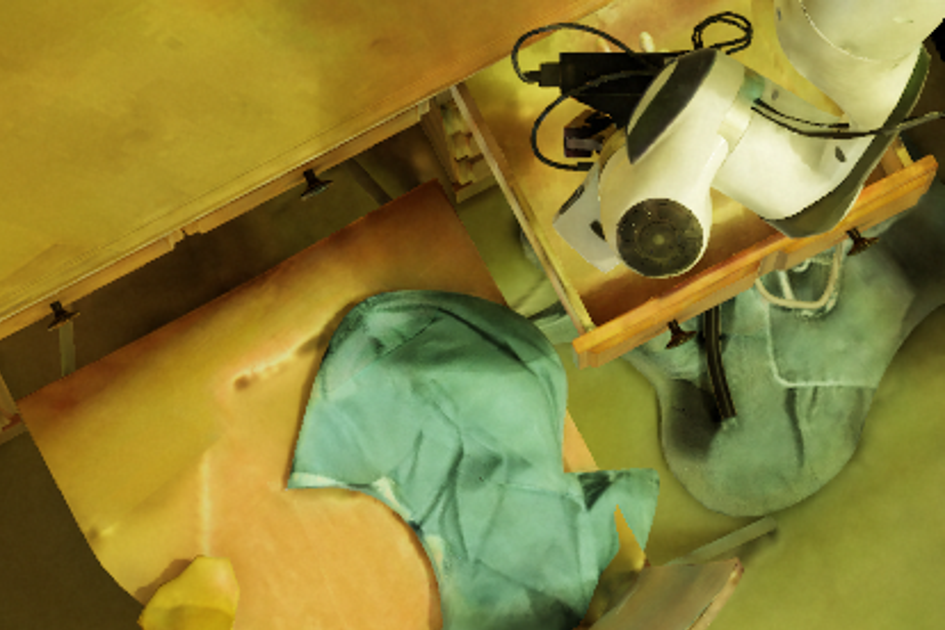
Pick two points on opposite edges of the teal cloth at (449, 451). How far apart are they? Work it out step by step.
Physical size ≈ 35.7 cm
Edge pixels: (338, 324), (588, 608)
Size in pixels = sqrt((588 - 338)^2 + (608 - 324)^2) = 378 px
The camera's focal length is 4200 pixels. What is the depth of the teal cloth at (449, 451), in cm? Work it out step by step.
Depth = focal length * physical size / size in pixels = 4200 * 35.7 / 378 = 396.7 cm
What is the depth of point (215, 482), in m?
4.011
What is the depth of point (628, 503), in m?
3.982
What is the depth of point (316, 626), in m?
3.992
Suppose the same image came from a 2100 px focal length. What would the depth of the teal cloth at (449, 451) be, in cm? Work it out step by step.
Depth = focal length * physical size / size in pixels = 2100 * 35.7 / 378 = 198.3 cm
